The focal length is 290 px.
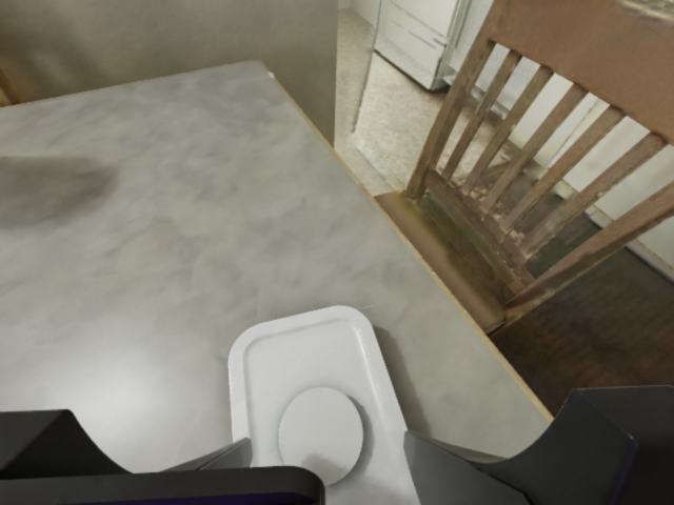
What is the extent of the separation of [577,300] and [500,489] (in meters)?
1.377

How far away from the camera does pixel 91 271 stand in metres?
0.276

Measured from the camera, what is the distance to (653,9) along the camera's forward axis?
1.151ft

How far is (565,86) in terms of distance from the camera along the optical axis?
1345mm

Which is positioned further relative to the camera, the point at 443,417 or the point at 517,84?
the point at 517,84

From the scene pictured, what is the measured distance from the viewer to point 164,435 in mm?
206

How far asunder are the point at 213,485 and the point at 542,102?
1.917 m

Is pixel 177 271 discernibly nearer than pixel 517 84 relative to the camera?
Yes

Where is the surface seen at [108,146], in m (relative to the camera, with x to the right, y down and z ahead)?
(-0.293, -0.136, 0.378)

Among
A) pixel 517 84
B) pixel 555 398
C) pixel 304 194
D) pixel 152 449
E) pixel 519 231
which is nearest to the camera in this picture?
pixel 152 449

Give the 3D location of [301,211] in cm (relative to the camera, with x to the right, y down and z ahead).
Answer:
(-3.9, -4.5, 32.6)

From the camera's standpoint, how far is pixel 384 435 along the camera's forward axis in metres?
0.183

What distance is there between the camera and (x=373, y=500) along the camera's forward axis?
166 mm

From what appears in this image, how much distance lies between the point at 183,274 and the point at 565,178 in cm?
179.6

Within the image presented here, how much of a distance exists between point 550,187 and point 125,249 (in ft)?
1.991

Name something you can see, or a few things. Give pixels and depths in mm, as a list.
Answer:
- chair (613, 67): 391 mm

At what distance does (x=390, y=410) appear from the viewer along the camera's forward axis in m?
0.189

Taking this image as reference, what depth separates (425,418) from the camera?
0.217 metres
